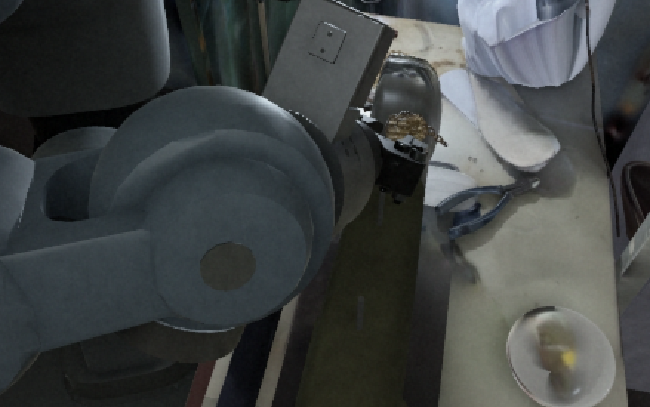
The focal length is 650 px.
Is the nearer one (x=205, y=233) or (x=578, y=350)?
(x=205, y=233)

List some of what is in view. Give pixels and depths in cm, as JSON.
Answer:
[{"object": "insole", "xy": [495, 98], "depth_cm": 98.3}, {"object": "white container", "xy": [542, 339], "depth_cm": 73.5}, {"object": "diagonal cutters", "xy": [468, 227], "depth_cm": 83.4}]

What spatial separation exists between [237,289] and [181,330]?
0.039 metres

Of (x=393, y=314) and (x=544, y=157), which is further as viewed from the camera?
(x=544, y=157)

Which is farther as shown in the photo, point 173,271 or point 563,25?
point 563,25

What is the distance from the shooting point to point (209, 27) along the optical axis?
4.248 feet

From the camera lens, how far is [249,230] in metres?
0.225

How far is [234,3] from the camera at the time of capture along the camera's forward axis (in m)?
1.244

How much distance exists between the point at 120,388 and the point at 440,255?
656 millimetres

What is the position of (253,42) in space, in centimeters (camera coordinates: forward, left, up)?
(131.8, 14.2, 32.5)

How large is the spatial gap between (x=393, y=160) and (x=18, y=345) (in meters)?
0.253

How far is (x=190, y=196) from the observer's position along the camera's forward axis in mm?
219

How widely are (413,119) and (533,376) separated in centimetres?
35.1

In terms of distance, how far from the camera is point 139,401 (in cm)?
119.7

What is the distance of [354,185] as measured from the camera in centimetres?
31.6

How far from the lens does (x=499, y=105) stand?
3.195ft

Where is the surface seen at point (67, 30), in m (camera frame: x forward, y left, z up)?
(0.605, 0.232, 0.157)

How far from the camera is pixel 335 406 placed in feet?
1.585
